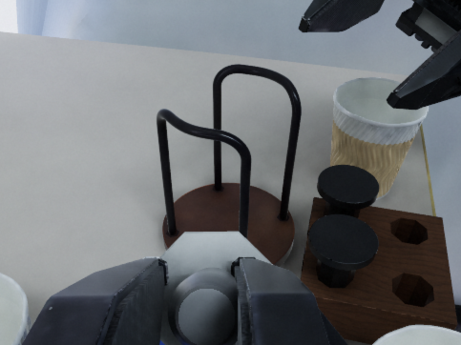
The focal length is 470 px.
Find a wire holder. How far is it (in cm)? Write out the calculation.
Location: (272, 225)
Endpoints: (160, 159), (293, 167)
Span in pixels = sqrt((293 - 160)^2 + (167 - 159)^2) = 133 px
Actual span ≈ 9.6 cm
Depth = focal length * actual span / span in pixels = 470 * 9.6 / 133 = 33.9 cm
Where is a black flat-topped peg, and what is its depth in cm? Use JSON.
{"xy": [343, 252], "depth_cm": 26.5}
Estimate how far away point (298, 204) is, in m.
0.40
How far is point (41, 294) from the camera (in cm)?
33.1
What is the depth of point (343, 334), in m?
0.30
